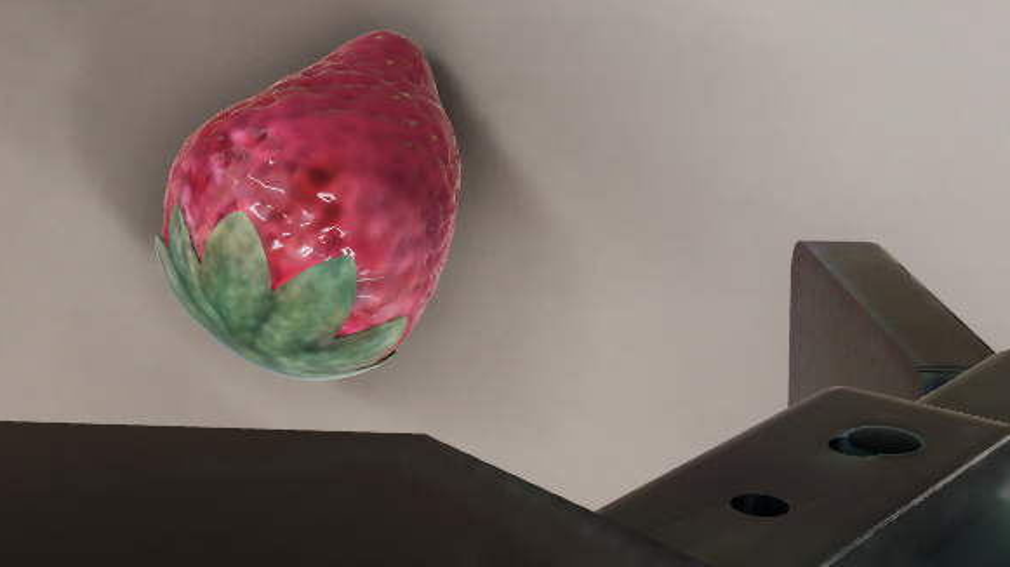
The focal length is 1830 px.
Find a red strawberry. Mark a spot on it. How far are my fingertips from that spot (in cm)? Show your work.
Where the fingertips would meet: pixel (297, 325), depth ≈ 16.6 cm
Red strawberry: pixel (355, 199), depth ≈ 18.0 cm
Forward = object depth − fingertip depth = 18.0 − 16.6 = 1.4 cm
Right of the fingertips ≈ 0.5 cm
Down from the fingertips ≈ -1.0 cm
Straight-line distance = √(forward² + right² + down²) = √(1.4² + 0.5² + (-1.0)²) = 1.8 cm
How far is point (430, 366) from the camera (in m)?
0.216
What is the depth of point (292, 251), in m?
0.179
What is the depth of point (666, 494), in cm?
7.8
